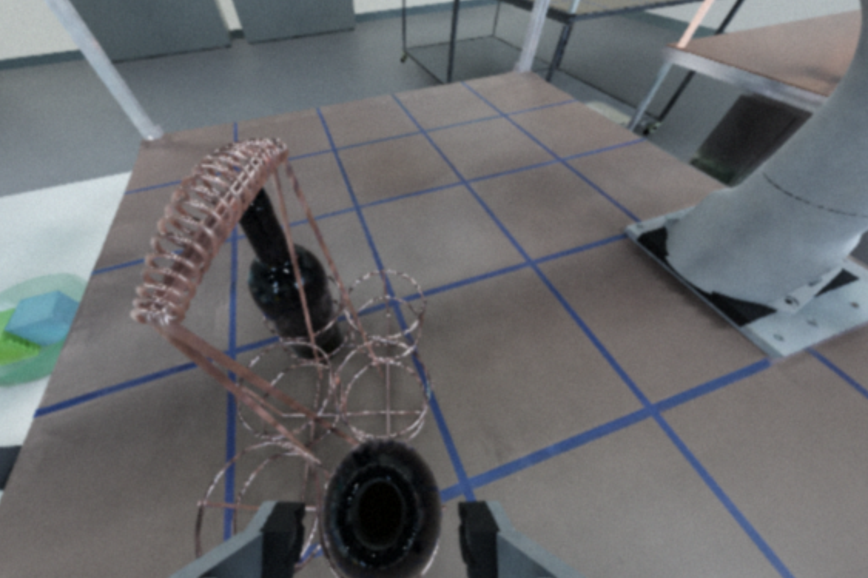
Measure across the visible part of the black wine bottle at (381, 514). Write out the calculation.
Real size ≈ 6.6 cm
Endpoints: (322, 514), (442, 514)
Size in the image = 442 − 322 = 120 px
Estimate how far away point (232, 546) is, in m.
0.09
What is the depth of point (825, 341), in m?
0.38
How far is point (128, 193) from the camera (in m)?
0.65
